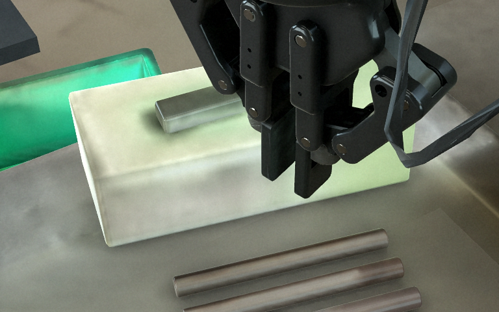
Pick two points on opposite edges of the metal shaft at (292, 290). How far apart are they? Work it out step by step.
Real span ≈ 1.2 cm
Edge pixels: (291, 282), (296, 304)
Span in the image = sqrt((296 - 291)^2 + (304 - 282)^2) = 23 px
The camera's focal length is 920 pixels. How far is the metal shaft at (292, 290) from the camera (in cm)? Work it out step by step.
Depth = focal length * real span / span in the image = 920 * 1.2 / 23 = 48.0 cm
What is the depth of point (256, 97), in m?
0.403
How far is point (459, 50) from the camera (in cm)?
185.1
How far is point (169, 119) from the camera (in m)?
0.517
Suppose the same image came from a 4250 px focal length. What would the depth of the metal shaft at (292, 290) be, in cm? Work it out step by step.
Depth = focal length * real span / span in the image = 4250 * 1.2 / 23 = 221.7 cm
